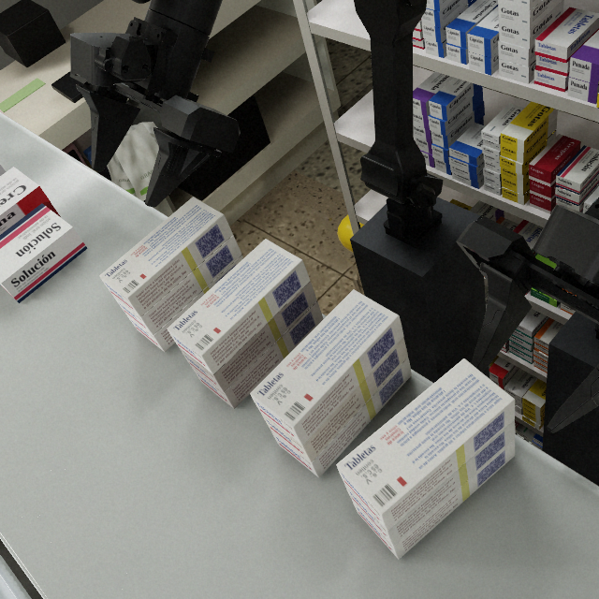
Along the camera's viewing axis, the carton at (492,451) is 0.451 m out.
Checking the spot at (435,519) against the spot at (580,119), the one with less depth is the spot at (435,519).
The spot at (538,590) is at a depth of 0.427 m.
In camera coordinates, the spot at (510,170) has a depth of 1.431 m.
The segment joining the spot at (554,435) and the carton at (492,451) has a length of 0.655 m.
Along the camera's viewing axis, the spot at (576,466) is 1.064 m out.
